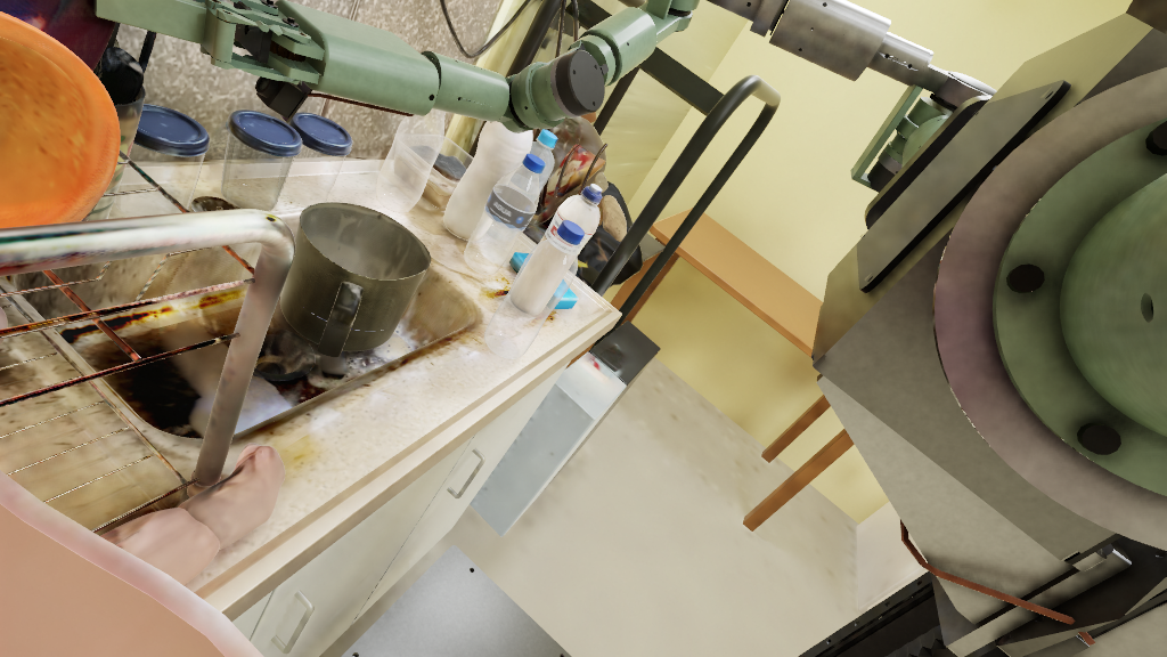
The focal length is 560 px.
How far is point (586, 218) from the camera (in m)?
0.825
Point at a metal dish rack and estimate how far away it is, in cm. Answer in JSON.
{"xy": [258, 313], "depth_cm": 35.2}
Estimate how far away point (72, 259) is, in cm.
23.1
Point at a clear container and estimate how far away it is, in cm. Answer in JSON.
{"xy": [253, 191], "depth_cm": 72.9}
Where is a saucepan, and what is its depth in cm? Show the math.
Position in the image: (377, 270)
Endpoints: (310, 341), (379, 212)
Size in the image = sqrt((379 - 310)^2 + (341 - 212)^2) = 146 px
Real size ≈ 21.6 cm
Depth = focal length * real size / size in the image = 560 * 21.6 / 146 = 82.8 cm
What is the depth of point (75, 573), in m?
0.073
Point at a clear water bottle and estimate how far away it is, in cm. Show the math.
Position in the image: (499, 215)
Endpoints: (472, 269), (531, 171)
Size in the image = sqrt((531 - 472)^2 + (269 - 171)^2) = 114 px
Real size ≈ 18.8 cm
Depth = focal length * real size / size in the image = 560 * 18.8 / 114 = 92.4 cm
